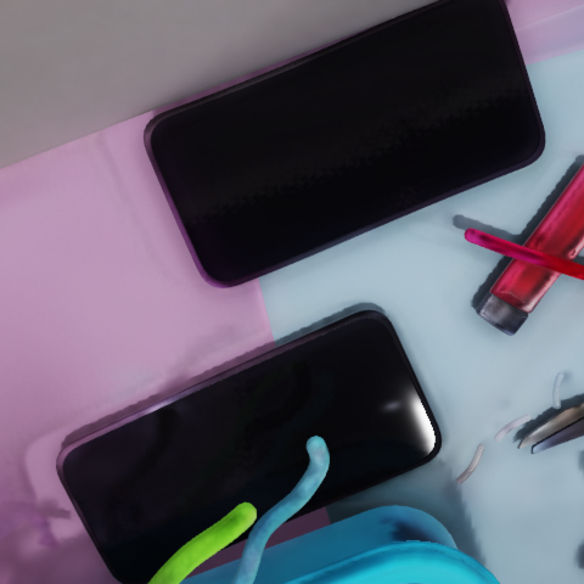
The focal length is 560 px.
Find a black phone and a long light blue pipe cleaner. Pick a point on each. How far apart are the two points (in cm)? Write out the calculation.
Black phone: at (434, 71), depth ≈ 24.6 cm
Long light blue pipe cleaner: at (253, 544), depth ≈ 20.8 cm
Offset across the image ≈ 20.4 cm
Depth offset = 24.6 − 20.8 = 3.8 cm
Total distance = √(offset across the image² + depth offset²) = √(20.4² + 3.8²) = 20.8 cm
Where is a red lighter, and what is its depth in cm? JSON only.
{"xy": [567, 228], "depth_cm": 25.4}
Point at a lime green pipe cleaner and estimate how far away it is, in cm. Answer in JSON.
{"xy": [169, 574], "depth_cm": 16.6}
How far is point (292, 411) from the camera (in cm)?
26.4
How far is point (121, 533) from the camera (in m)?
0.265
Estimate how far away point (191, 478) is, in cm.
26.5
